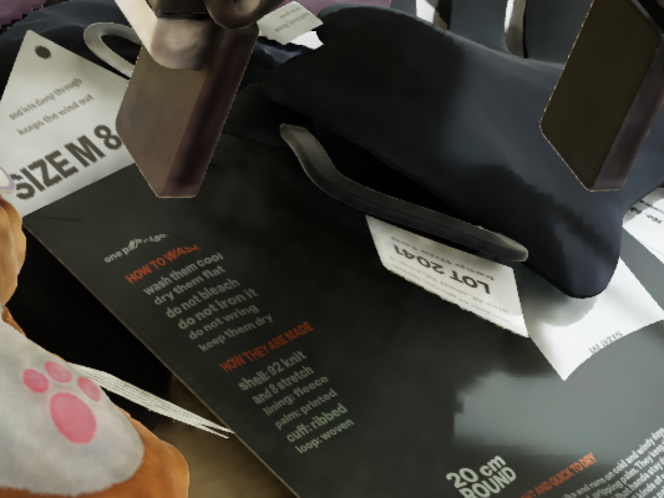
<question>Along the viewing direction, how far away is the spot at pixel column 214, row 359, in mm?</question>
<answer>Looks like 617 mm.</answer>
<question>How far from the camera would you say the spot at pixel column 572, row 239 is, in mm?</question>
<answer>I'd say 654 mm.</answer>
<question>distance camera the spot at pixel column 69, row 425
Report lengths in mm.</question>
<answer>520 mm or so.</answer>
<question>Assess if the spot at pixel column 601, row 148 is at a larger distance from the camera than the spot at pixel column 628, row 326.</question>
<answer>nope</answer>
